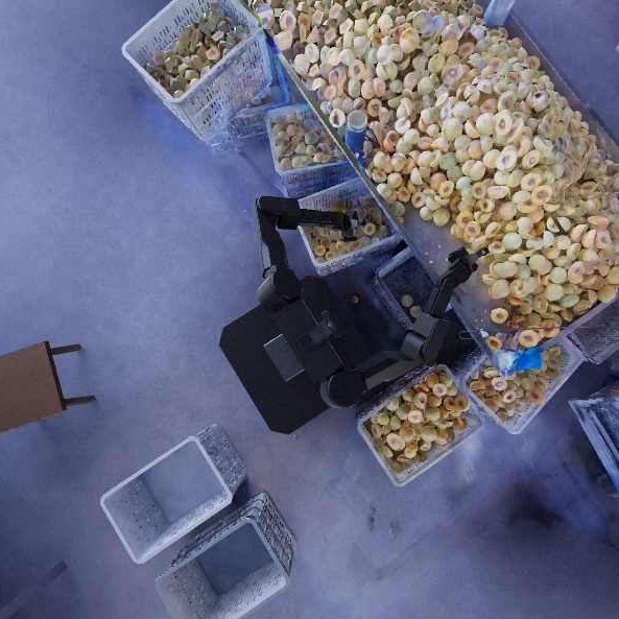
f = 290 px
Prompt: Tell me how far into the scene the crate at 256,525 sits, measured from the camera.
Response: 1.34 meters

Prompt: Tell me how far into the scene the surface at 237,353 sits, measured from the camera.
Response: 1.46 meters

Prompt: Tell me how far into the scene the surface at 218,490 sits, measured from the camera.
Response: 1.63 meters

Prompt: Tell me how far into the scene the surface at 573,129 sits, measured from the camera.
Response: 1.16 meters

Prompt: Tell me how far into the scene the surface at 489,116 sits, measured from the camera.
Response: 1.05 meters

